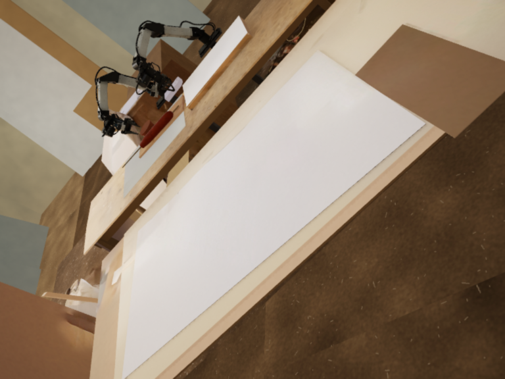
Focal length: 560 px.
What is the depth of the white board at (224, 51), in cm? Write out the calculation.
Physical size ≈ 55.8 cm
Edges: (185, 101), (246, 25)
Apparent size = √((246 - 185)² + (101 - 25)²) = 97 px
Depth = focal length × physical size / apparent size = 560 × 55.8 / 97 = 322.1 cm
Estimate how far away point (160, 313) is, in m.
2.53
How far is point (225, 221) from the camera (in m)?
2.47
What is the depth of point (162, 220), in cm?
302.4
